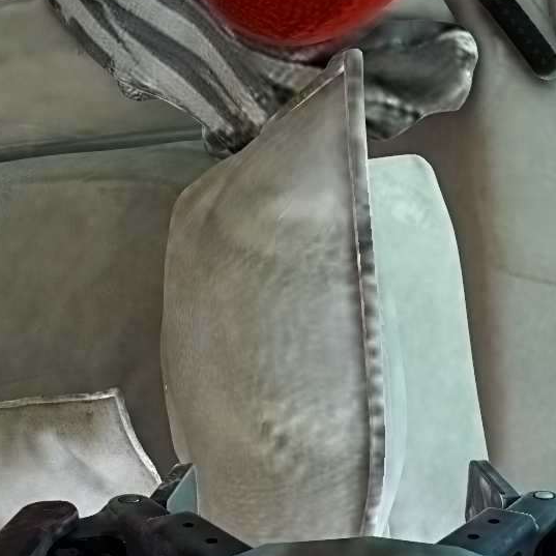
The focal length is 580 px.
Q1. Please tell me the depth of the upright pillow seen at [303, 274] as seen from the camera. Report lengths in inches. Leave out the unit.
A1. 9.3

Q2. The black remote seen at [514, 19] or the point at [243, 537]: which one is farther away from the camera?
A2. black remote seen at [514, 19]

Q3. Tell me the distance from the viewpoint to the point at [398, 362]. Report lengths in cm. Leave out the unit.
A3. 24.2

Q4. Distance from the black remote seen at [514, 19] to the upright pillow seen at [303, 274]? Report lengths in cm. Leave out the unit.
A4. 38.4

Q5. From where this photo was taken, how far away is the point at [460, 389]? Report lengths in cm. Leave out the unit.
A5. 43.6

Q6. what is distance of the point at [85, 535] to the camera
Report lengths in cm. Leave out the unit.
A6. 12.1

